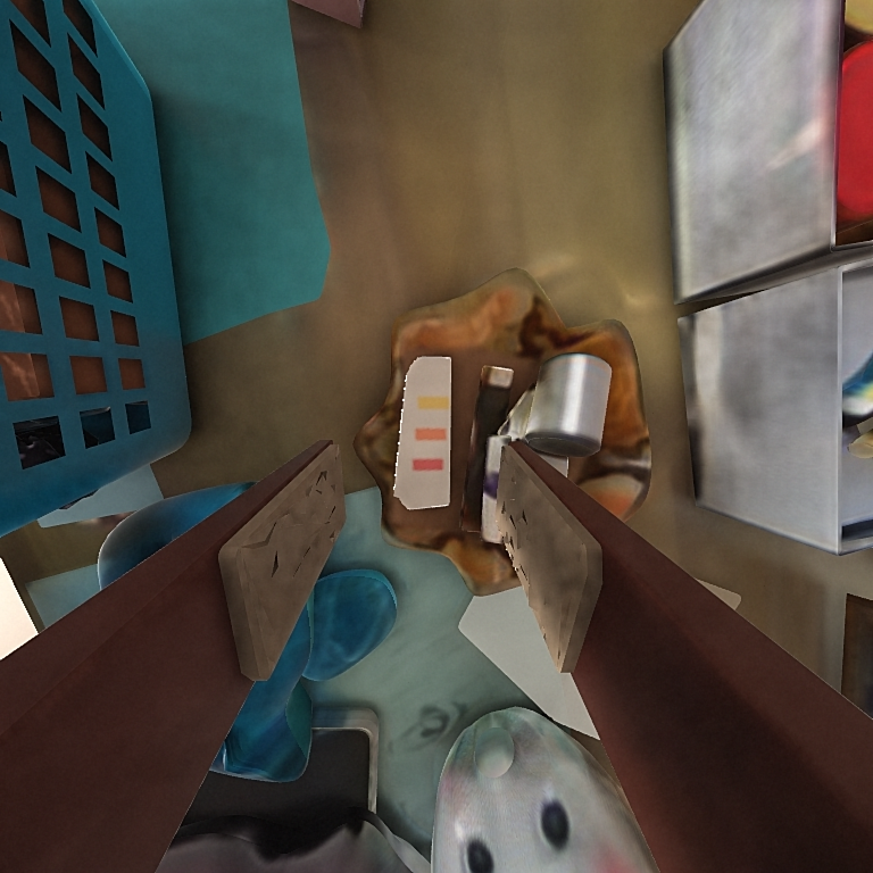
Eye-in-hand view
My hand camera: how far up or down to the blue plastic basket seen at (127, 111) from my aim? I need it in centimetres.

12.6 cm up

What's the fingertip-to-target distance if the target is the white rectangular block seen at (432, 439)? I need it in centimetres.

6.4 cm

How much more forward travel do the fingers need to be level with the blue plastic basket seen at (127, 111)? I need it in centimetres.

8.0 cm

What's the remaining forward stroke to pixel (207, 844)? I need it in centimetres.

1.7 cm

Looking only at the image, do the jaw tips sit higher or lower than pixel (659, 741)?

higher

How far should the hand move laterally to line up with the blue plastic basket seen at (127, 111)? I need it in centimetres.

11.7 cm to the left

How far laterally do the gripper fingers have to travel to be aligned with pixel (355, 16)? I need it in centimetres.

3.0 cm to the left

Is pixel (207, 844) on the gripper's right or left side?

left

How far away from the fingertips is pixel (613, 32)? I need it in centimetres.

25.2 cm

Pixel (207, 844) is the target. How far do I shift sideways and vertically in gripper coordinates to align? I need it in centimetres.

12.6 cm to the left, 23.4 cm down

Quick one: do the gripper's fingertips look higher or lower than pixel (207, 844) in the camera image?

higher

